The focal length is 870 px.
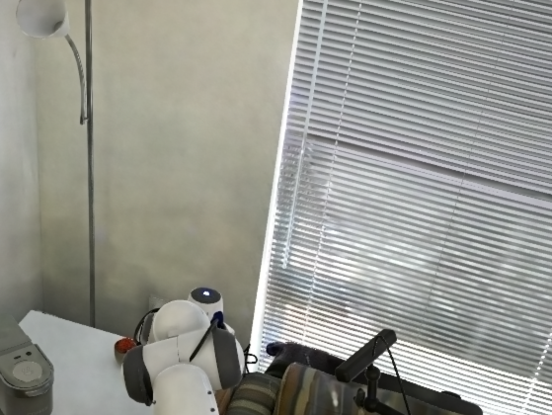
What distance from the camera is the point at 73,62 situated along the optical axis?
8.222 ft

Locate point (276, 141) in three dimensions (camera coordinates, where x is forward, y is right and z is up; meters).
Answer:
(2.441, 0.000, 0.184)

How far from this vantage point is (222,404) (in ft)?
7.565

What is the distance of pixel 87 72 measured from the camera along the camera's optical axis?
7.023 ft

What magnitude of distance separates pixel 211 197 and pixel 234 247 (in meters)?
0.180

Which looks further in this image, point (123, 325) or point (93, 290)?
point (123, 325)

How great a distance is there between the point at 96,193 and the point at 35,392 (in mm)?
1010

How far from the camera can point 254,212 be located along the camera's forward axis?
8.457 feet

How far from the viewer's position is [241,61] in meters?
2.353

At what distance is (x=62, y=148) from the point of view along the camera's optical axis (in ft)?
8.748

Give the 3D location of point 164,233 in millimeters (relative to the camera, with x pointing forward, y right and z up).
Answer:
(2712, -351, -82)

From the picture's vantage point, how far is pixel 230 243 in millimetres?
2657

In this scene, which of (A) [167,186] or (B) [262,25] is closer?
(B) [262,25]

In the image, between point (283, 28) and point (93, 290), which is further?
point (93, 290)

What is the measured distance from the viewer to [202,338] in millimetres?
1501

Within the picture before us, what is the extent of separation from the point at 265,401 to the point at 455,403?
658 mm

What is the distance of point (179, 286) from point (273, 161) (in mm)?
589
